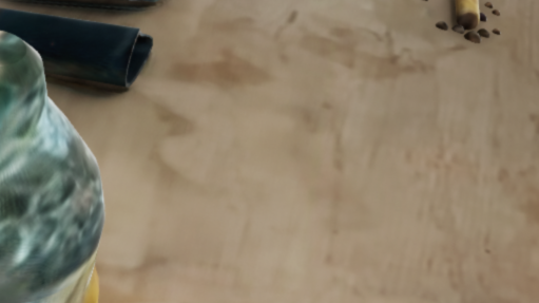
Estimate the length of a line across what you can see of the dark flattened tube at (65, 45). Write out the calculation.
Actual size: about 1.9 cm
Edges: (60, 74), (70, 18)
Apparent size = sqrt((70 - 60)^2 + (74 - 18)^2) = 57 px
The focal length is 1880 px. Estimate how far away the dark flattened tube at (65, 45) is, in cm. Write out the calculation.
Depth = focal length * actual size / apparent size = 1880 * 1.9 / 57 = 62.7 cm
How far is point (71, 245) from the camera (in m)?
0.462
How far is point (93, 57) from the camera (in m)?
0.627
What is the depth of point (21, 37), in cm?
63.2
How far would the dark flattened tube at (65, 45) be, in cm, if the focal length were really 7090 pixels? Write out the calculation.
Depth = focal length * actual size / apparent size = 7090 * 1.9 / 57 = 236.3 cm
